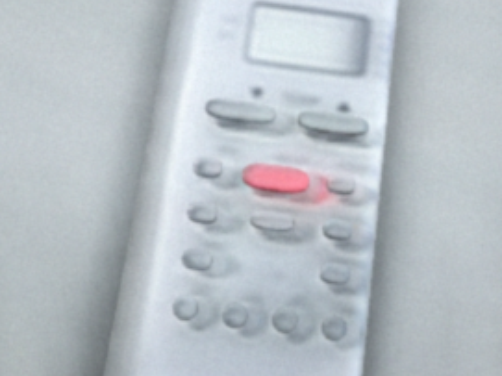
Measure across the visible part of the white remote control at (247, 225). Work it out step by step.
Actual size: about 5.0 cm
Edge pixels: (135, 210), (373, 243)
Size in the image = sqrt((373 - 135)^2 + (243 - 210)^2) = 240 px
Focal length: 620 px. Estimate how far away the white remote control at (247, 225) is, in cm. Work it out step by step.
Distance from the camera = focal length * actual size / size in the image = 620 * 5.0 / 240 = 12.9 cm
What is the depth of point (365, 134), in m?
0.135
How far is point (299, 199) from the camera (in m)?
0.131
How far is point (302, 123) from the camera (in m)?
0.131
